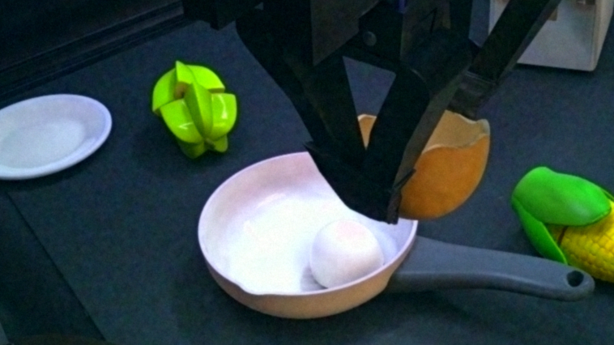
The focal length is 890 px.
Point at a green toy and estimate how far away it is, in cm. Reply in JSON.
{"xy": [206, 112], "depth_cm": 55.4}
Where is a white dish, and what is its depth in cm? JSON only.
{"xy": [28, 135], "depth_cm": 61.4}
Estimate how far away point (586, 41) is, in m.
0.591
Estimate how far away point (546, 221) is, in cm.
44.4
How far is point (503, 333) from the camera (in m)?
0.430
